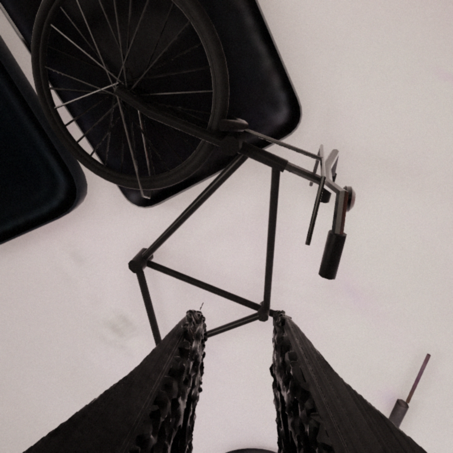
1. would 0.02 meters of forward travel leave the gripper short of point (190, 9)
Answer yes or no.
yes
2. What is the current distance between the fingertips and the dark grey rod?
0.132 meters
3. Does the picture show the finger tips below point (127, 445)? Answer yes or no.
no
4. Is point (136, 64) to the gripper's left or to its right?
left
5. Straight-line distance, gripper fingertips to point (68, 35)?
0.110 meters
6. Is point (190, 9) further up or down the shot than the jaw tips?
up
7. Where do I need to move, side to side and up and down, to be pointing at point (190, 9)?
left: 0.015 meters; up: 0.085 meters
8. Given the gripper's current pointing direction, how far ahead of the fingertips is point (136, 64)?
0.049 meters
